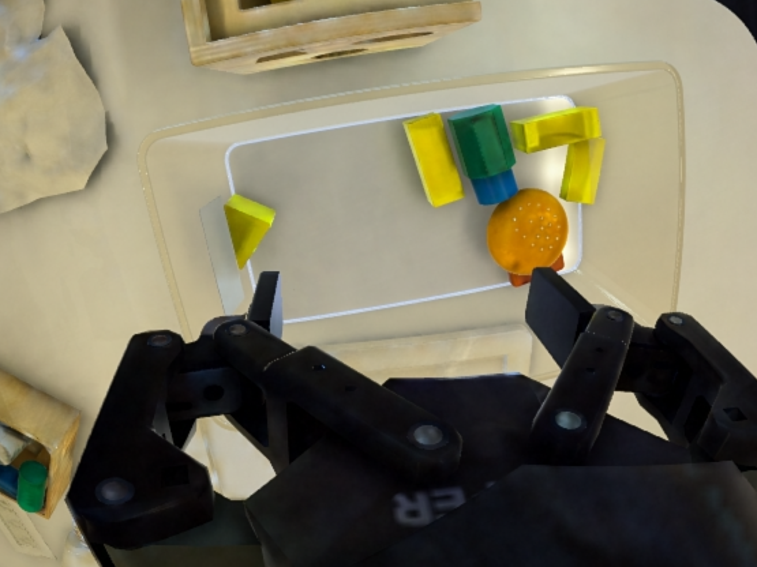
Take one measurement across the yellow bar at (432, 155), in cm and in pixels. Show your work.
Real span ≈ 6.7 cm
Endpoints: (420, 116), (448, 202)
Span in the image = √((448 − 420)² + (202 − 116)²) = 90 px
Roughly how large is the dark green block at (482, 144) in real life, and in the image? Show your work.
Real span ≈ 5.0 cm
Endpoints: (472, 109), (492, 175)
Span in the image = √((492 − 472)² + (175 − 109)²) = 69 px
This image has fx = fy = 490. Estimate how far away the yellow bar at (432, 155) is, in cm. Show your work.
Distance = focal length × real span / span in the image = 490 × 6.7 / 90 = 36.5 cm
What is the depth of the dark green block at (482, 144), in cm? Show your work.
Distance = focal length × real span / span in the image = 490 × 5.0 / 69 = 35.5 cm
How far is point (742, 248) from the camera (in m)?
0.394
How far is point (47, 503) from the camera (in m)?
0.399
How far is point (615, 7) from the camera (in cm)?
33.6
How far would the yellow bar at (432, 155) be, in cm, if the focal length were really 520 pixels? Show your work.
Distance = focal length × real span / span in the image = 520 × 6.7 / 90 = 38.7 cm
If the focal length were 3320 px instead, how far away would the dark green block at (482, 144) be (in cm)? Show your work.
Distance = focal length × real span / span in the image = 3320 × 5.0 / 69 = 240.6 cm
